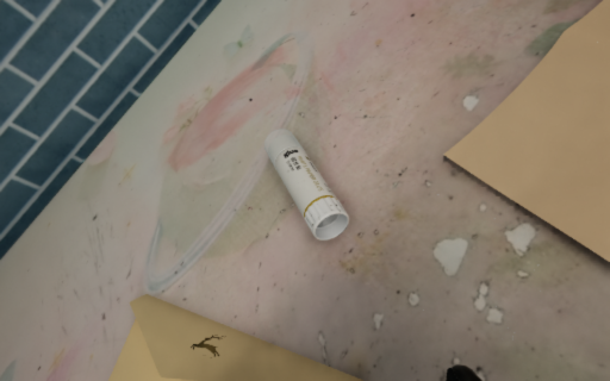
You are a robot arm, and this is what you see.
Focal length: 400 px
Taking point column 493, row 81 as the reference, point column 24, row 49 is farther away by 21.6 cm.
Measured from the camera, the white glue stick at column 305, row 188 is 26.2 cm away.
Depth comparison of point column 265, row 183 and point column 560, row 82: the farther is point column 265, row 183.
Comparing point column 330, row 353 with point column 198, row 112, the nearer to the camera is point column 330, row 353.
Point column 54, row 332 sits 39.3 cm from the camera.
A straight line from the white glue stick at column 305, row 188 to point column 560, row 82 would be 15.8 cm long.
